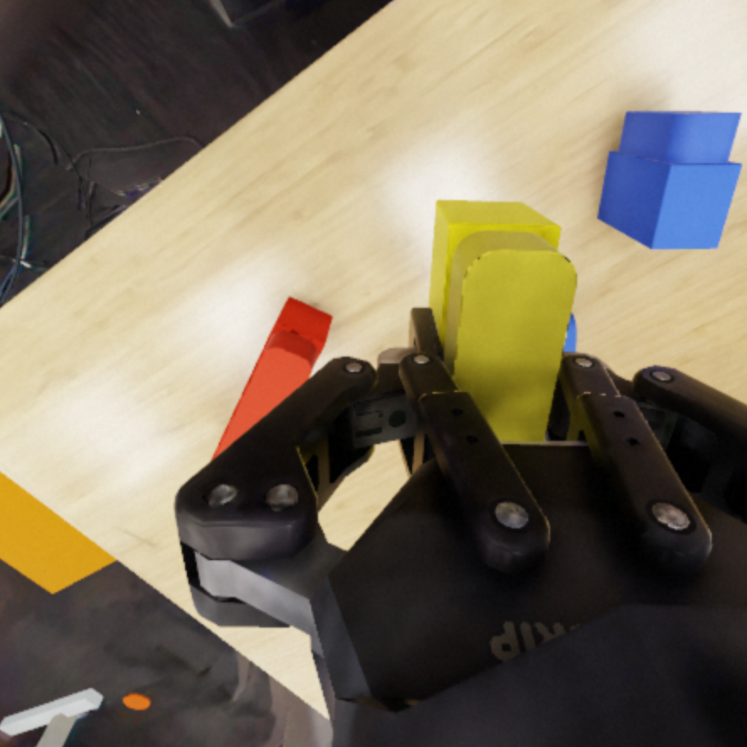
How far above or below the gripper's pointing line does the small blue toy block at (650, 201) sit in the in-hand camera (inches)? up: 1.5
I need to line up with the small blue toy block at (650, 201). How far sideways (inches)? right: 3.6
What depth does the camera see the small blue toy block at (650, 201) at (inches)? 8.5
